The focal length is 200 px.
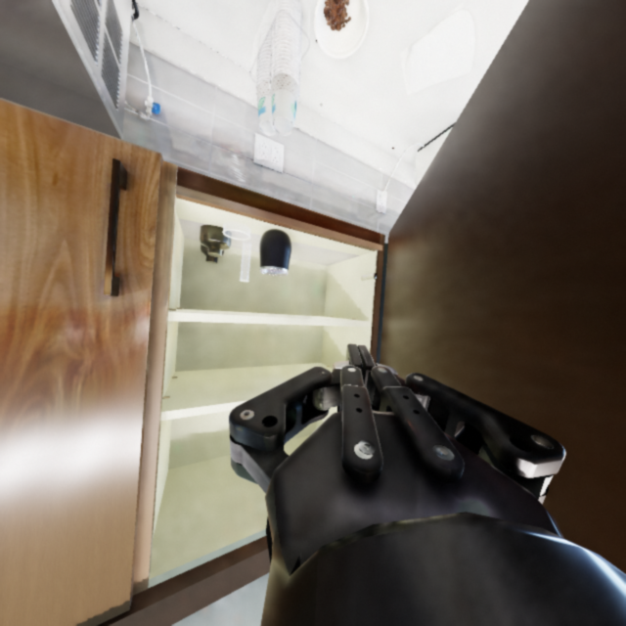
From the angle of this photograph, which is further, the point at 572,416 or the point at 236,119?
the point at 236,119

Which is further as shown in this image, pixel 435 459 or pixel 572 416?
pixel 572 416

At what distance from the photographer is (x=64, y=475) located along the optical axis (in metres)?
0.332

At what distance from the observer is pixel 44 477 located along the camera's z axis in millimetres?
322

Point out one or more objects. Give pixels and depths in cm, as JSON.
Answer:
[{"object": "black tumbler", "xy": [269, 249], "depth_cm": 52.8}, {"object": "translucent container", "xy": [231, 232], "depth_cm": 57.3}, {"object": "dark stepped cylinder", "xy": [210, 237], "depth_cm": 54.9}]

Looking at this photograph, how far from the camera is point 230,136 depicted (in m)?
0.735

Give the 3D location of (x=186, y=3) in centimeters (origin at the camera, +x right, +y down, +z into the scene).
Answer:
(-36.9, -90.2, 59.0)

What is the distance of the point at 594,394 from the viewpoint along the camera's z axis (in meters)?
0.109

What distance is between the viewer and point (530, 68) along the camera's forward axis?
0.163 m

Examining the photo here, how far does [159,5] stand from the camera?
1.962 ft

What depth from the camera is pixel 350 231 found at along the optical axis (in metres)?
0.607

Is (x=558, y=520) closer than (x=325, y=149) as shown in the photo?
Yes

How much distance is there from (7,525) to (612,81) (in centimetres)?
79.4

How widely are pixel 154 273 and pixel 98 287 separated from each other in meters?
0.081

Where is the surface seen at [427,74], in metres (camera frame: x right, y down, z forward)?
(0.407, -0.844, 0.718)

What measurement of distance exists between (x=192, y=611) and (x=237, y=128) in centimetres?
134.6

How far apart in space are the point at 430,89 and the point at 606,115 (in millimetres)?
1026

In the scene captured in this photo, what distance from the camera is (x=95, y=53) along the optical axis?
41.3cm
